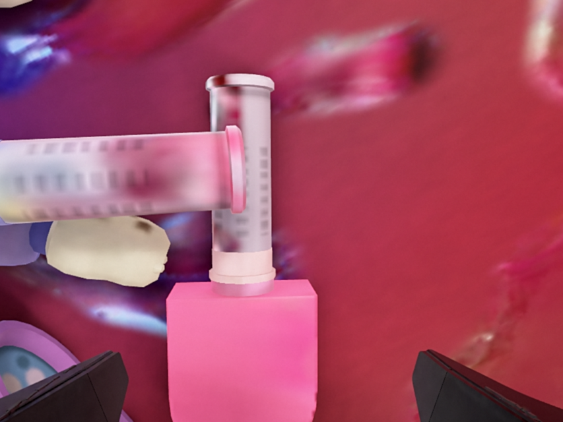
Measured from the camera, is the toy at (26, 185) farther than point (356, 99)?
1) No
2) Yes
1) No
Of the two, point (362, 322) and point (282, 330), which one is farther back?
1) point (362, 322)
2) point (282, 330)
1) point (362, 322)
what depth is point (505, 122) at
1) 0.310 meters
2) 0.195 meters
2) 0.195 meters
